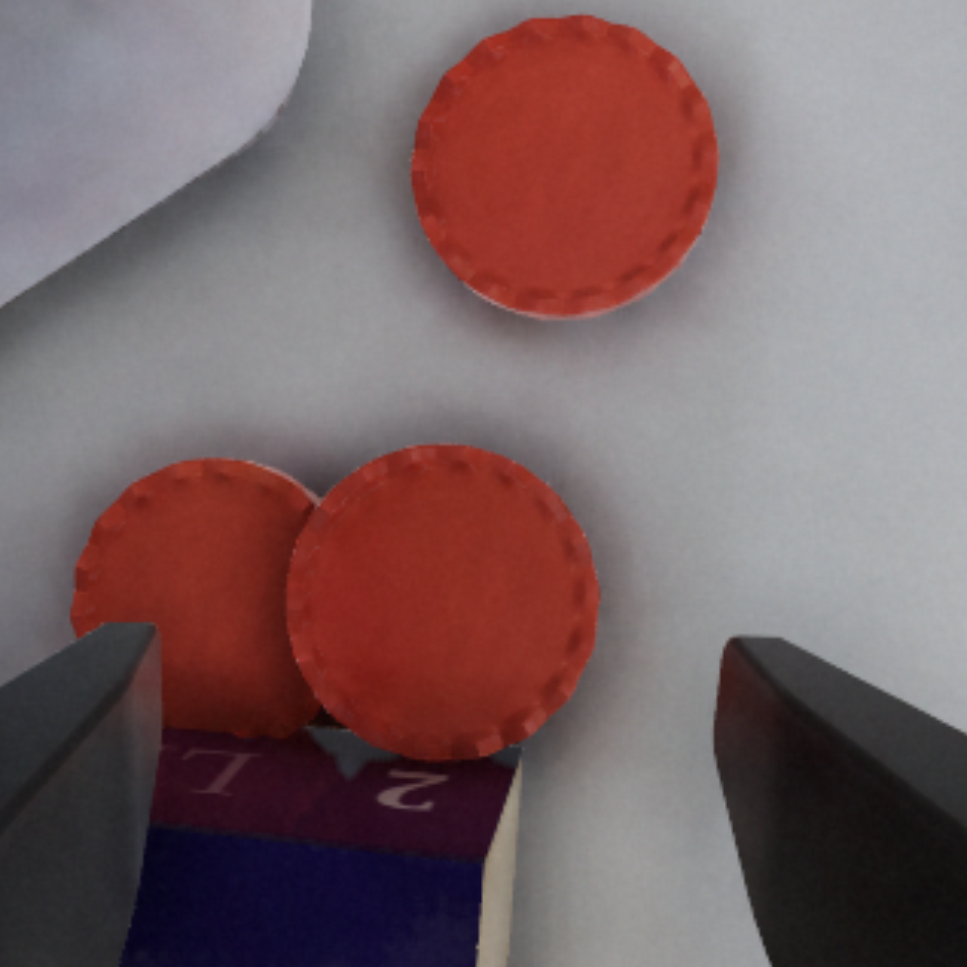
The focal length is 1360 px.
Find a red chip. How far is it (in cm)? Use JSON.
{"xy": [410, 587], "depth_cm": 14.0}
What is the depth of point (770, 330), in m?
0.144
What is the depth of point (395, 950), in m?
0.118
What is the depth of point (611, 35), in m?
0.144
